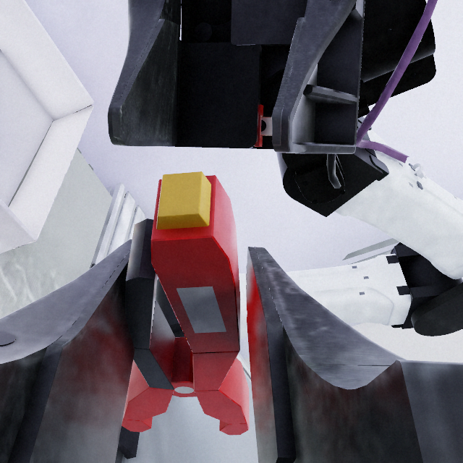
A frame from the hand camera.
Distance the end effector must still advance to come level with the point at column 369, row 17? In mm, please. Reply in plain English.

The gripper's remaining advance to be level with the point at column 369, row 17 is 197 mm.

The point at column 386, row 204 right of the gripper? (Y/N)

Y

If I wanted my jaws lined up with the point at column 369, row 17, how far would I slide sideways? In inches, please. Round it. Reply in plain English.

Relative to the jaws, the side-to-side position of the point at column 369, row 17 is 4 in right.

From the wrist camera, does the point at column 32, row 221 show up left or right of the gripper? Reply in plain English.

For alignment with the point at column 32, row 221, the direction of travel is left.

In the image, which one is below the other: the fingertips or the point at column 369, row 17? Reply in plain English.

The fingertips appear below the point at column 369, row 17 in the image.

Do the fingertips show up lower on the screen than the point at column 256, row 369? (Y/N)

N.

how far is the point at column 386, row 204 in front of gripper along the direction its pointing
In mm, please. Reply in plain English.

Along the gripper's pointing direction, the point at column 386, row 204 lies ahead of the fingertips by 183 mm.

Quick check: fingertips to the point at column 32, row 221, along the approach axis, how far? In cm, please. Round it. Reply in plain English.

In the pointing direction, the distance still to close between the jaws and the point at column 32, row 221 is 22 cm.

